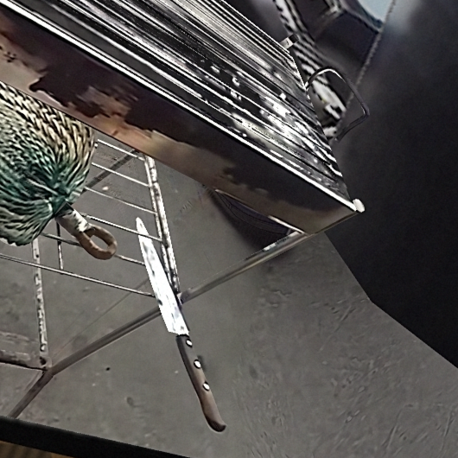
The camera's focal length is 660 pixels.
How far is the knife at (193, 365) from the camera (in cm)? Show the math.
Real span ~ 28.4 cm
Endpoints: (142, 235), (223, 439)
Apparent span = sqrt((223 - 142)**2 + (439 - 235)**2) = 219 px
Depth = focal length * real span / apparent span = 660 * 28.4 / 219 = 85.6 cm
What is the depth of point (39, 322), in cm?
109.2
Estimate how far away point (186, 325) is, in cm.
85.7
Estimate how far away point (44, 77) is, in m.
0.518
